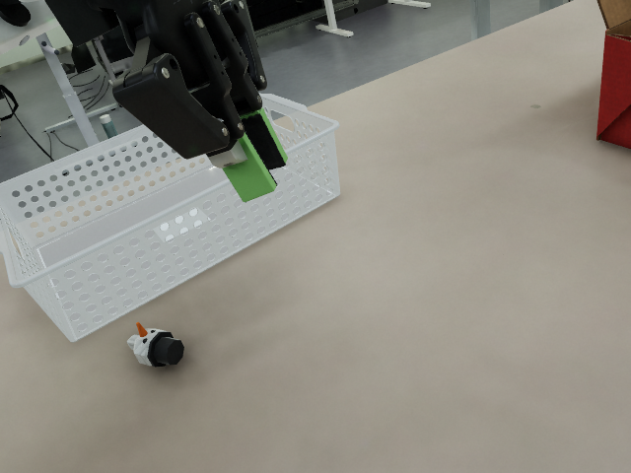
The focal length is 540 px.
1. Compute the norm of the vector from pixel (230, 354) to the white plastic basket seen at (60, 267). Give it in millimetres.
135
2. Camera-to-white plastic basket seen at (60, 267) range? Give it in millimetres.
384
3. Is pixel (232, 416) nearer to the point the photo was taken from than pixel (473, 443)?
Nope.
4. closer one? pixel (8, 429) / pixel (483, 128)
pixel (8, 429)
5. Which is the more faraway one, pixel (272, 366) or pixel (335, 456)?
pixel (272, 366)
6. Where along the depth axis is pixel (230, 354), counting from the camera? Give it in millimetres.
379
